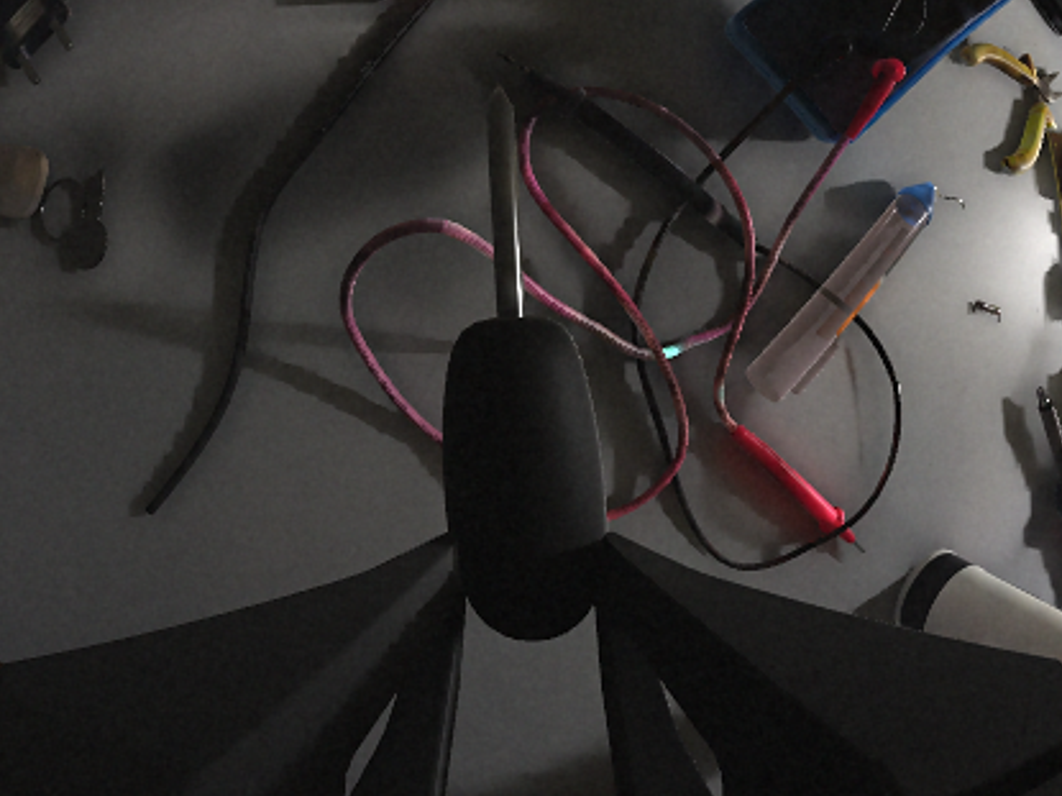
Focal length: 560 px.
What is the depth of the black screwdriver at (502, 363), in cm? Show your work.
Real size ~ 1.9 cm
Edges: (448, 368), (580, 356)
Size in pixels = sqrt((580 - 448)**2 + (368 - 356)**2) = 133 px
Distance = focal length * real size / size in pixels = 560 * 1.9 / 133 = 8.0 cm
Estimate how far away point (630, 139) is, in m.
0.182
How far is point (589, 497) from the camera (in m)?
0.082
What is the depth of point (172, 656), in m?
0.029
